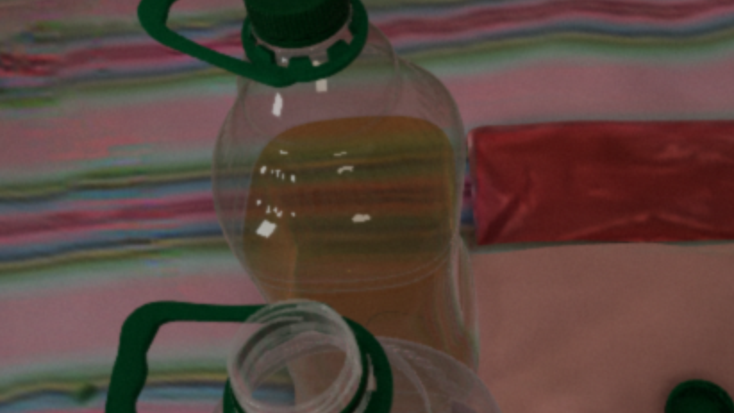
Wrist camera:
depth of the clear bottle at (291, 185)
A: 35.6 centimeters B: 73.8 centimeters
A
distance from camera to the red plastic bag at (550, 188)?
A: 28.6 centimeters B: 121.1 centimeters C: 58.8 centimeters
C
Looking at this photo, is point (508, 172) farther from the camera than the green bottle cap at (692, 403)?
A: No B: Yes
B
